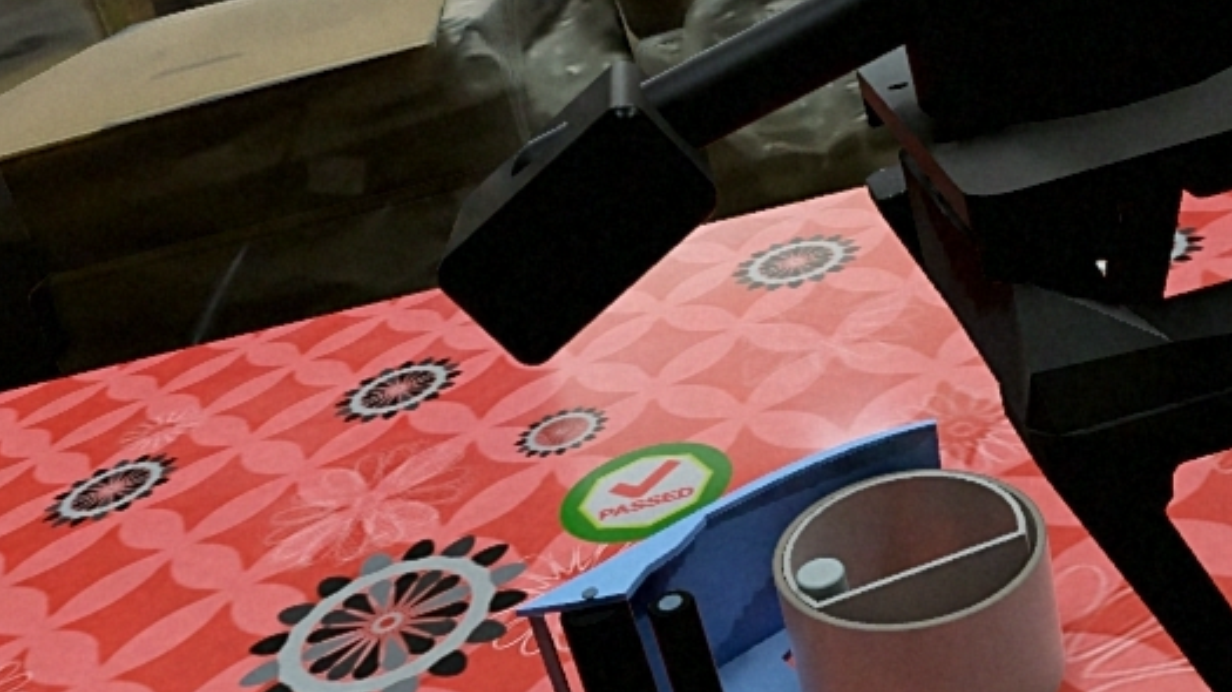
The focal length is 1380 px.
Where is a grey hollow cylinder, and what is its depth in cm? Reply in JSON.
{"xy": [993, 657], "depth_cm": 38.3}
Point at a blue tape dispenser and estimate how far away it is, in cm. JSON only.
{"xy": [677, 615], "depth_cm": 39.8}
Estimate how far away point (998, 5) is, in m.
0.203
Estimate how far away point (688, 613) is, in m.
0.399
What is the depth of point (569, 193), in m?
0.206
